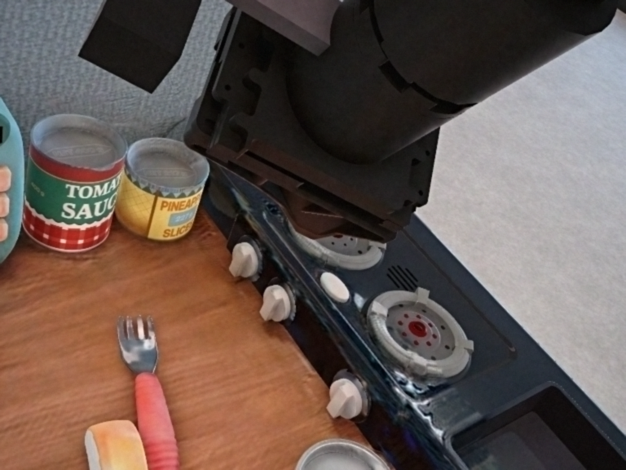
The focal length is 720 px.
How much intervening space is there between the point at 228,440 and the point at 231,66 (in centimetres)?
28.4

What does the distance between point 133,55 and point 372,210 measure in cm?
11.5

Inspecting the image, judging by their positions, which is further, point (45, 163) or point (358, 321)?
point (358, 321)

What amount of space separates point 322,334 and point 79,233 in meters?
0.194

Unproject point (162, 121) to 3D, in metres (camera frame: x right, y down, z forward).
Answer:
(-0.140, -0.105, 0.667)

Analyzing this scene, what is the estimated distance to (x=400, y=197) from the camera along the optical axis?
286 mm

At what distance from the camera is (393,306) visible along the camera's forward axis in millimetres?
557

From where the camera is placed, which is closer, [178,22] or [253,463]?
[178,22]

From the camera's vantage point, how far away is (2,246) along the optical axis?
488 millimetres

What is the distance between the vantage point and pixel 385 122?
0.810 ft

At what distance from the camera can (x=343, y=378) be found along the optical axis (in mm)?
509

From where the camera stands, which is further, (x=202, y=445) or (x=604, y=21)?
(x=202, y=445)

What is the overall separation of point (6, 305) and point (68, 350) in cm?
5.5

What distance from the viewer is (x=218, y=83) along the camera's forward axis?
26.1cm

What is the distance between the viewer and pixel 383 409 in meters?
0.487

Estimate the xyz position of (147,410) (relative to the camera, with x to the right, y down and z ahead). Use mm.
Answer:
(-103, 110, 449)

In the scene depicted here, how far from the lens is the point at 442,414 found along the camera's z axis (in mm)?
491
